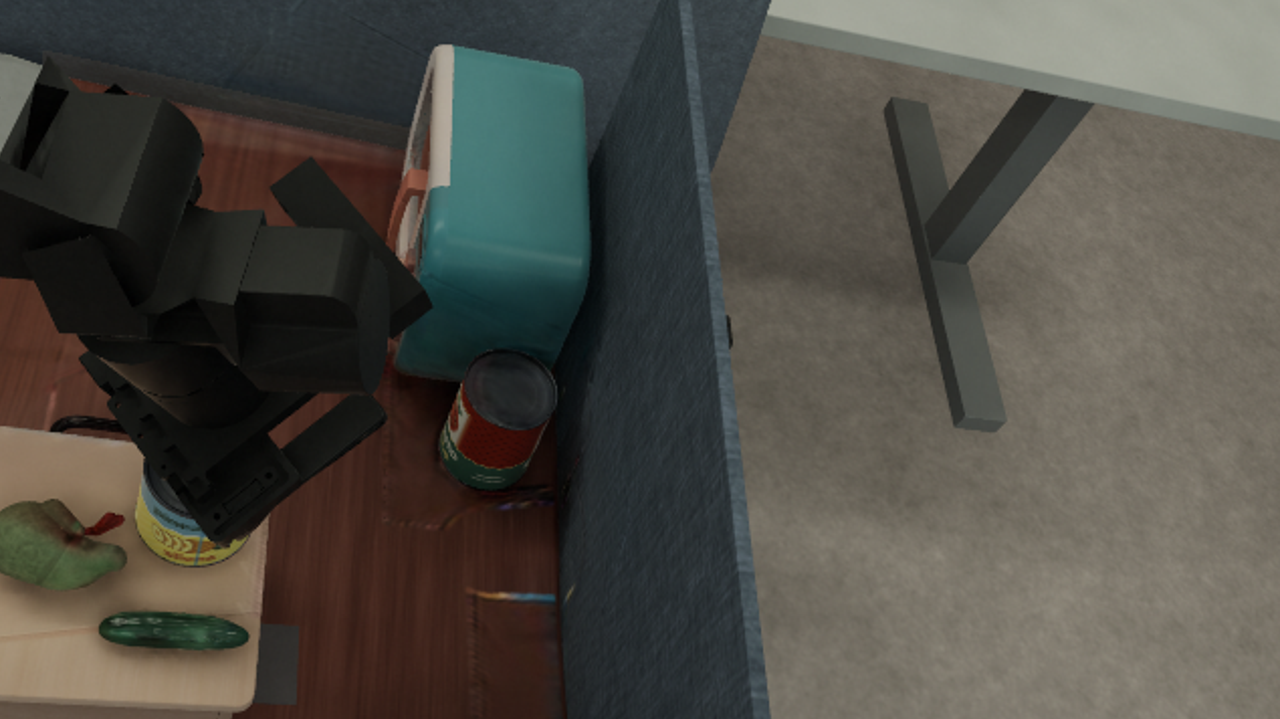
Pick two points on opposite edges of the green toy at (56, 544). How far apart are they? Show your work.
Real size: about 4.1 cm
Edges: (46, 587), (66, 507)
Size in the image = sqrt((66 - 46)^2 + (587 - 507)^2) = 82 px
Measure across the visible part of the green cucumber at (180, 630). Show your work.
Real size: about 7.5 cm
Edges: (99, 627), (250, 634)
Size in the image = sqrt((250 - 99)^2 + (634 - 627)^2) = 151 px
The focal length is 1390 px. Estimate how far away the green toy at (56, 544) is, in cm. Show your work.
Distance = focal length * real size / size in the image = 1390 * 4.1 / 82 = 69.5 cm
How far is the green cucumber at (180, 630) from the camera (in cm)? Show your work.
Distance = focal length * real size / size in the image = 1390 * 7.5 / 151 = 69.0 cm
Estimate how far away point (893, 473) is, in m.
1.955
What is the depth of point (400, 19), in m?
1.142
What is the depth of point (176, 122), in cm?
53.3
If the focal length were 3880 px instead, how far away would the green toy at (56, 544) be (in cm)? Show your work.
Distance = focal length * real size / size in the image = 3880 * 4.1 / 82 = 194.0 cm
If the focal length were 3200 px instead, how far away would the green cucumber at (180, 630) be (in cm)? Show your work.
Distance = focal length * real size / size in the image = 3200 * 7.5 / 151 = 158.9 cm
